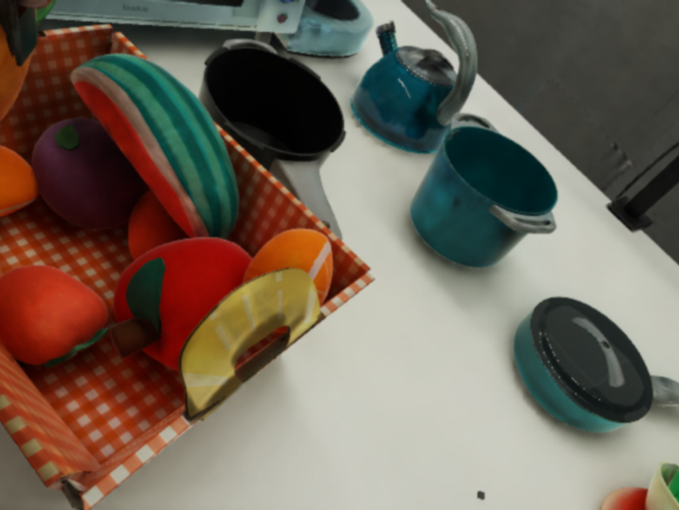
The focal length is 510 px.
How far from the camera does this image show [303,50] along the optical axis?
0.615 meters

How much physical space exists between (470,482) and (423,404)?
58 millimetres

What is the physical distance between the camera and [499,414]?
38.3 centimetres

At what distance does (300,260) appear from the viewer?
0.257m

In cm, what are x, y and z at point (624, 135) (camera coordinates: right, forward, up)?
(59.5, 106.6, 25.0)

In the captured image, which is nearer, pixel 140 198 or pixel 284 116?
pixel 140 198

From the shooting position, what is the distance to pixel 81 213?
321 millimetres

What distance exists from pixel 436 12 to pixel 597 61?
678mm

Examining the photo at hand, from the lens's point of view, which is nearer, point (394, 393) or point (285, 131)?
point (394, 393)

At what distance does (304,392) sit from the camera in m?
0.342

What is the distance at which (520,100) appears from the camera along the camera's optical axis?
3.943ft

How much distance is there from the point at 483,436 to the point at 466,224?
0.170 metres

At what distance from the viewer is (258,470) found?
0.300 meters

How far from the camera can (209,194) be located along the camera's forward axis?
0.980ft

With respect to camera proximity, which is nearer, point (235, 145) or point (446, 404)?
point (235, 145)

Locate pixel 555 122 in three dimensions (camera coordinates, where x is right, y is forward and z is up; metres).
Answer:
(0.479, 1.131, 0.293)

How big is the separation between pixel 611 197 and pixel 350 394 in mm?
978
